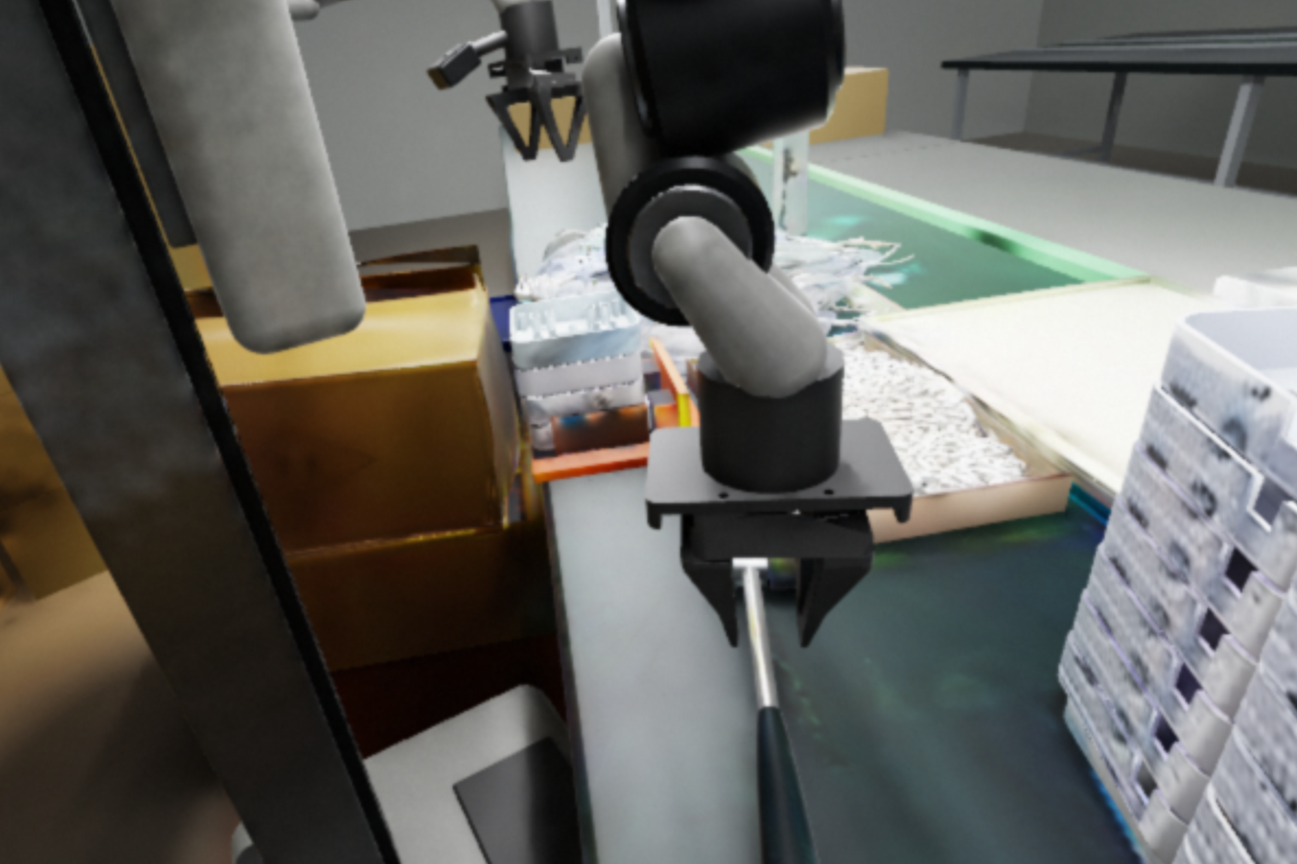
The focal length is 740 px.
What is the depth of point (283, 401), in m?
0.971
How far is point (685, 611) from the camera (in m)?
0.457
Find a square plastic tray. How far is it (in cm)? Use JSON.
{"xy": [530, 329], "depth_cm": 68.5}
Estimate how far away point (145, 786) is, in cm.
132.5
